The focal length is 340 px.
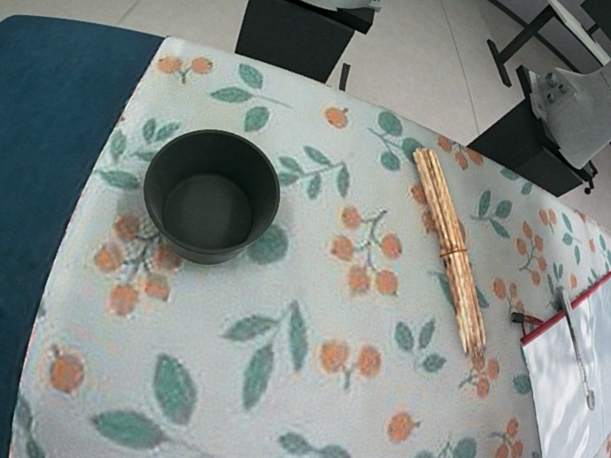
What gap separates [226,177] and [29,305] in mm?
164

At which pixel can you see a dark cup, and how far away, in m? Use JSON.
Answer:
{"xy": [235, 198], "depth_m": 0.228}

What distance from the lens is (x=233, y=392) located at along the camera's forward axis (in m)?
0.191

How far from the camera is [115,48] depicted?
24.8 cm

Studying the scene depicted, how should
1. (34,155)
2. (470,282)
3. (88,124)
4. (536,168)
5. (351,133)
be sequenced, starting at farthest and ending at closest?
(536,168), (351,133), (470,282), (88,124), (34,155)

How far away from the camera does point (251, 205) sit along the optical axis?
0.228 meters

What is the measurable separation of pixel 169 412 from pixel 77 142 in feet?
0.661

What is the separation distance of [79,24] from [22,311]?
27.7 cm

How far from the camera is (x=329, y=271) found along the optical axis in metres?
0.242

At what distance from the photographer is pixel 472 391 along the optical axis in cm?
24.5

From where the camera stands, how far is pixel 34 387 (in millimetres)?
146

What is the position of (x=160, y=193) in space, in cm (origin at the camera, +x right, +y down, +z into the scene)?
(-9.0, -2.2, 19.6)

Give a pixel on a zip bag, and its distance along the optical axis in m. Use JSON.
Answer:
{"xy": [551, 367], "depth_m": 0.286}

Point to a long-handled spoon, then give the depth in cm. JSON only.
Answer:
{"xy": [591, 399], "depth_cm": 28.7}

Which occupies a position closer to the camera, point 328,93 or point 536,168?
point 328,93

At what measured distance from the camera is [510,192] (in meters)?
0.358

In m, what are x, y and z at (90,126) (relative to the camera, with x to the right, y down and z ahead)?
(-0.168, -0.079, 0.217)

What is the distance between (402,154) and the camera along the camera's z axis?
31.1 centimetres

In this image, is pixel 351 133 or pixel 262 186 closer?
pixel 262 186

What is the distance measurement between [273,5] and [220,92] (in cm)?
18.3
